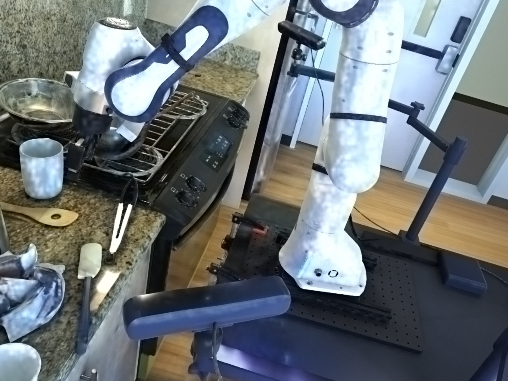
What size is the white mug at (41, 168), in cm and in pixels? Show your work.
True size: about 14.6 cm
Edges: (41, 138), (41, 198)
Size in pixels = 198 - 138 = 60 px
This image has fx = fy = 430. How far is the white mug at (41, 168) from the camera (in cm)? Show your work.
Depth = focal length * true size / size in pixels = 430 * 14.6 / 60 = 104.6 cm
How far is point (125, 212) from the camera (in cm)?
103.1
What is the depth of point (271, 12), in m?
0.755
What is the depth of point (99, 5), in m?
1.667
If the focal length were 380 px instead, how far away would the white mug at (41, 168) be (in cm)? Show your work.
Depth = focal length * true size / size in pixels = 380 * 14.6 / 60 = 92.5 cm
